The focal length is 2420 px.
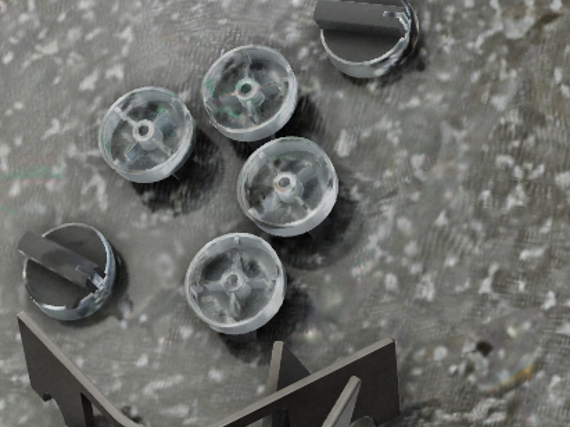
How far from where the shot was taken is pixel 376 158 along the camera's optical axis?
1.028 metres

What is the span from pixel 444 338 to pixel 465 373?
1.8 cm

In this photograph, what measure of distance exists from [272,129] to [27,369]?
0.148 meters

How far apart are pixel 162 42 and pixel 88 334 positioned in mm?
142

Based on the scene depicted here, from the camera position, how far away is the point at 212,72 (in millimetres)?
1047

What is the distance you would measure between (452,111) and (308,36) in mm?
80

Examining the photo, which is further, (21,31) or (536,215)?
(21,31)

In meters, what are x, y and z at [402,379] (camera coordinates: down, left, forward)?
(0.067, -0.048, 0.982)

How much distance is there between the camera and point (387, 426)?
3.200 feet

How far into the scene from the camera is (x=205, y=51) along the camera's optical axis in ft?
3.539

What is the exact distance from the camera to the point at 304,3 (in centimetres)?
107.3

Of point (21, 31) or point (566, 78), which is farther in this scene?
point (21, 31)

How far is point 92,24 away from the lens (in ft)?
3.625

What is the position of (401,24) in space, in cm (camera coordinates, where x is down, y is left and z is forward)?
(-8.0, -4.9, 103.0)

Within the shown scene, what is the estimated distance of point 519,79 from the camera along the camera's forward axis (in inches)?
40.24

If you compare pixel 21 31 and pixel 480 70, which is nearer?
pixel 480 70

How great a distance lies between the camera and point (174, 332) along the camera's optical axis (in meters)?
1.025
